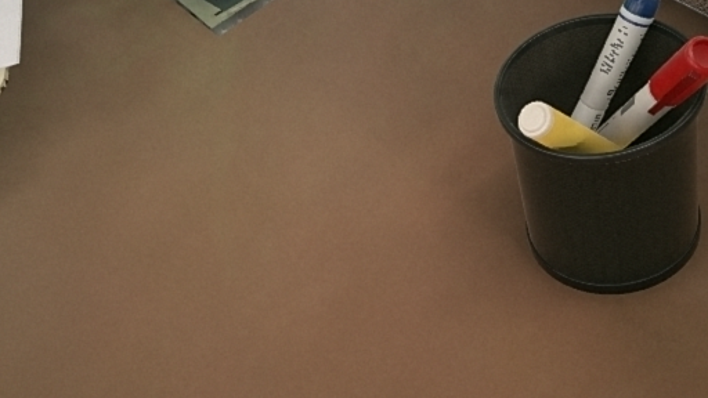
**Question:** depth from camera for the blue capped white marker at (609, 76)
**Answer:** 511 mm

**Question:** Range to the surface at (44, 241)?
**Answer:** 652 mm

**Question:** Of the surface at (10, 2) and the surface at (539, 87), which sits deeper in the scene?
**Answer:** The surface at (10, 2)

**Question:** So is the surface at (394, 202) further from the camera than 500 mm, would you say?
**Answer:** Yep

